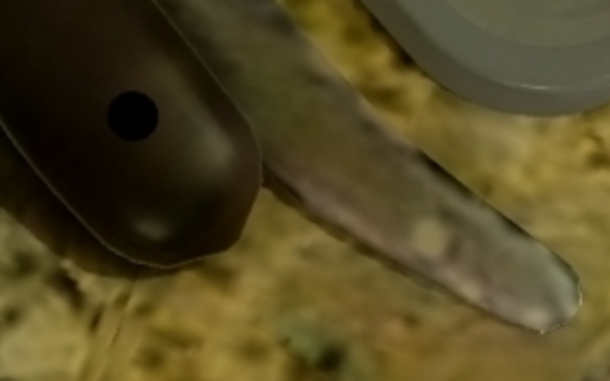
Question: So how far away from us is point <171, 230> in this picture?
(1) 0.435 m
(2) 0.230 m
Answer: 2

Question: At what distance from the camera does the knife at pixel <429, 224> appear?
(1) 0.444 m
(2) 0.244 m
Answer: 2

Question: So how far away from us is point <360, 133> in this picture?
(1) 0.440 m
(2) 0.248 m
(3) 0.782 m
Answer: 2

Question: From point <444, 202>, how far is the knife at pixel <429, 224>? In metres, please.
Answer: 0.005 m

